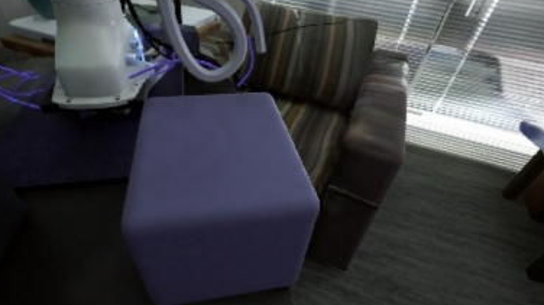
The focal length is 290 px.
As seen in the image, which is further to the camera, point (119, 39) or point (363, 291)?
point (363, 291)

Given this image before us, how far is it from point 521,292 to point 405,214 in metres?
0.485

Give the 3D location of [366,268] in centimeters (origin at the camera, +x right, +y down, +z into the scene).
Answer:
(37.6, 47.1, 117.8)

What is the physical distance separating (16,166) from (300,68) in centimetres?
101.0

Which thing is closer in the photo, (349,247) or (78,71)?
(78,71)

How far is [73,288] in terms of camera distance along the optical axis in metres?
0.307

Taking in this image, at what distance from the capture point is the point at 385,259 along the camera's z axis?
1218mm

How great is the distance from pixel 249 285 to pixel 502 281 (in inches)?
53.32

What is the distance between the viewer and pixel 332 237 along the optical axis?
1022mm

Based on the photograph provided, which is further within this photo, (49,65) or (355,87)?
(355,87)

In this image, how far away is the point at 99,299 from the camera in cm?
30.1

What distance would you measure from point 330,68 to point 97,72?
0.907m

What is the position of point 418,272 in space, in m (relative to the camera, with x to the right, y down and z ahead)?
(0.586, 0.488, 1.188)

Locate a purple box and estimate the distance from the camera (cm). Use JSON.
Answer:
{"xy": [181, 234], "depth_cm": 22.2}

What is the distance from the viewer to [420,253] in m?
1.257

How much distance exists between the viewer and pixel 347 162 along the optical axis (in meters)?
0.808

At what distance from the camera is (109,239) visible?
0.357m

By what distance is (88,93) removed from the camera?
1.618ft
